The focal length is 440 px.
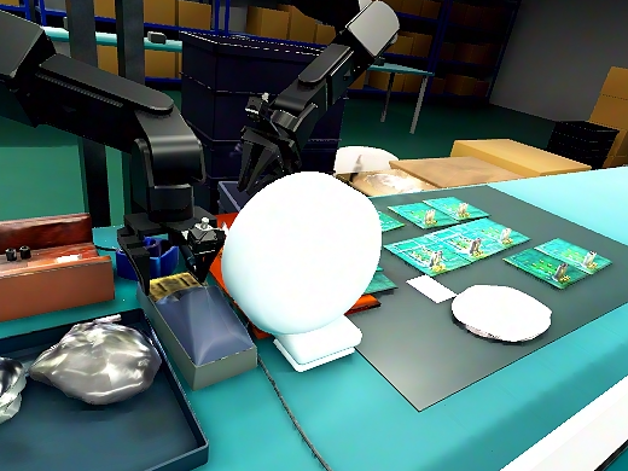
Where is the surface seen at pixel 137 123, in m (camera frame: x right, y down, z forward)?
(-0.209, -0.132, 0.518)

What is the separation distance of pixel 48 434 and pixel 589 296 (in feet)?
2.852

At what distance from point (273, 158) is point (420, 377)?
398mm

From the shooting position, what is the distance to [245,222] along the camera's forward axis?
0.475m

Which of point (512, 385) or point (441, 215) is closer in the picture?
point (512, 385)

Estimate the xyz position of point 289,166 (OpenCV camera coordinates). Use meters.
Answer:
(-0.042, -0.118, 0.745)

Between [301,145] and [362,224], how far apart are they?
11.84 inches

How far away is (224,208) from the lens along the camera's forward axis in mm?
1569

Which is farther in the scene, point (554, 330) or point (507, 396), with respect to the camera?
point (554, 330)

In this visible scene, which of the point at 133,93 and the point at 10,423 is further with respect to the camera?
the point at 133,93

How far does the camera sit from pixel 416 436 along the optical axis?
18.54 inches

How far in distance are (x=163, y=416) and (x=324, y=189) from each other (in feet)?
0.948

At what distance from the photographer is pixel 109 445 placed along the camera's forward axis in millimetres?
404

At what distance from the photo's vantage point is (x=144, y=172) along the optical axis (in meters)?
0.501

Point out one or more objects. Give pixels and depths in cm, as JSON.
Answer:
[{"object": "white fan", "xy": [283, 272], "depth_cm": 47.0}, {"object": "brown fixture", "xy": [54, 267], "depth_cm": 54.1}, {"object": "soldering iron stand", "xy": [179, 317], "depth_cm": 50.6}, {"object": "green board", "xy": [579, 260], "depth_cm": 93.7}]

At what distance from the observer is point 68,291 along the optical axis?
1.832ft

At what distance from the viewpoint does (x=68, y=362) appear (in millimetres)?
435

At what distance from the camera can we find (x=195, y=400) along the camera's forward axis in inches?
18.45
